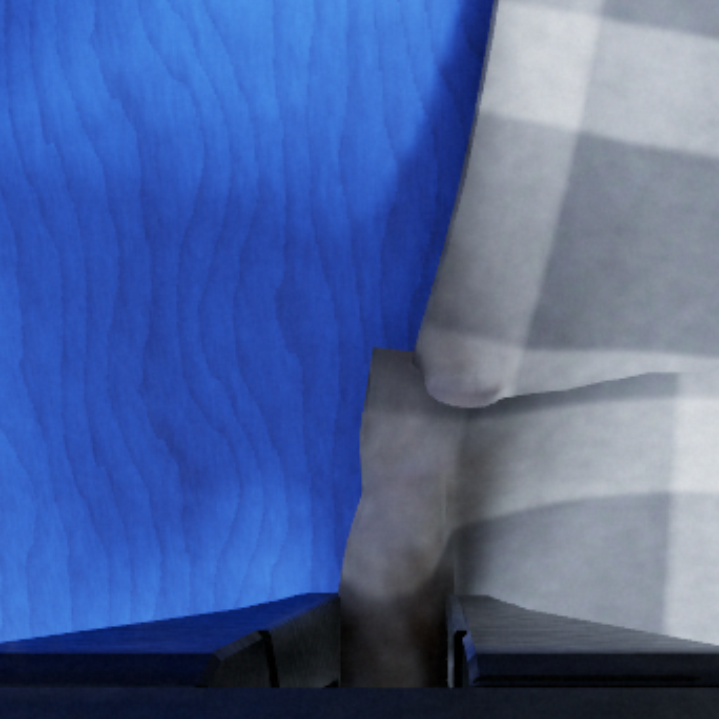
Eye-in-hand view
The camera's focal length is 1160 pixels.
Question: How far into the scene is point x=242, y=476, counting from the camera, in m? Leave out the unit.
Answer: 0.215

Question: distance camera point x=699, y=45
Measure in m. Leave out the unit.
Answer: 0.139

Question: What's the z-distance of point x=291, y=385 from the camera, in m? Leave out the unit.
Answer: 0.201

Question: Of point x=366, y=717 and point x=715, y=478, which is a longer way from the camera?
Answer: point x=715, y=478

